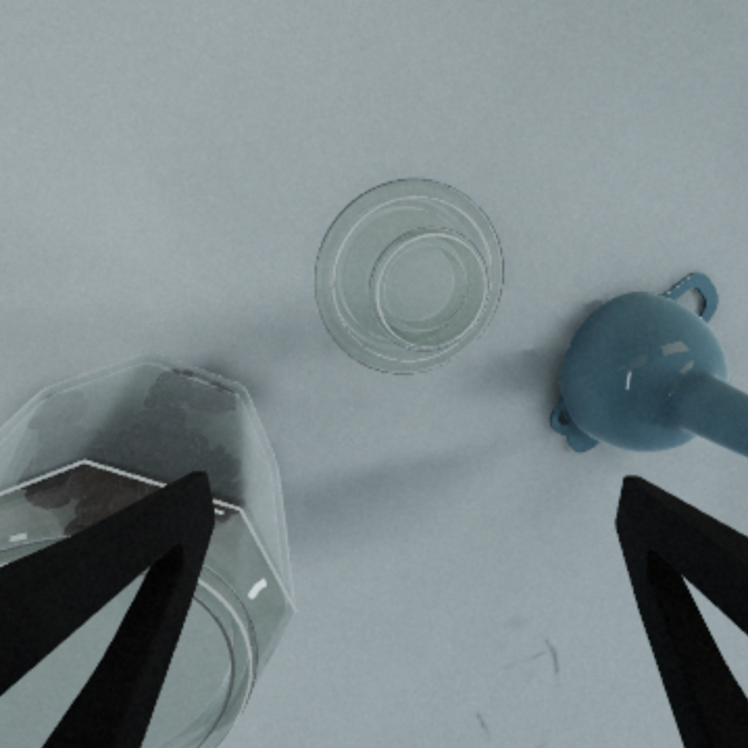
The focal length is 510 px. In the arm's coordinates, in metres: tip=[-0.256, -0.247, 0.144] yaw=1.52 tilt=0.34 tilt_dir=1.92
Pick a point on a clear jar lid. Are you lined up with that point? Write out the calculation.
Clear jar lid: pixel (436, 263)
Going straight down, the gripper lands at: (319, 316)
Gap right in the picture ~ 0.045 m
Gap up in the picture ~ 0.033 m
Picture right, in the arm's axes = (cos(yaw), sin(yaw)) = (cos(1.52), sin(1.52)) = (0.051, 0.999)
Picture up, in the arm's axes = (-sin(yaw), cos(yaw)) = (-0.999, 0.051)
Move = gap right * picture right + gap up * picture up = 0.045 * (0.051, 0.999) + 0.033 * (-0.999, 0.051) = (-0.031, 0.047) m
New position = tip + move = (-0.256, -0.247) + (-0.031, 0.047) = (-0.287, -0.200) m
Distance to move = sqrt((-0.031)**2 + 0.047**2) = 0.056 m
Lined up (within 0.02 m)? 0.056 >= 0.02, so no
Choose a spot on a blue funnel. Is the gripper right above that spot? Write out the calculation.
Blue funnel: pixel (619, 396)
Going straight down, the gripper lands at: (319, 316)
Gap right in the picture ~ 0.157 m
Gap up in the picture ~ -0.047 m
Picture right, in the arm's axes = (cos(yaw), sin(yaw)) = (cos(1.52), sin(1.52)) = (0.051, 0.999)
Picture up, in the arm's axes = (-sin(yaw), cos(yaw)) = (-0.999, 0.051)
Move = gap right * picture right + gap up * picture up = 0.157 * (0.051, 0.999) + (-0.047) * (-0.999, 0.051) = (0.055, 0.154) m
New position = tip + move = (-0.256, -0.247) + (0.055, 0.154) = (-0.201, -0.093) m
Distance to move = sqrt(0.055**2 + 0.154**2) = 0.164 m
Lined up (within 0.02 m)? 0.164 >= 0.02, so no
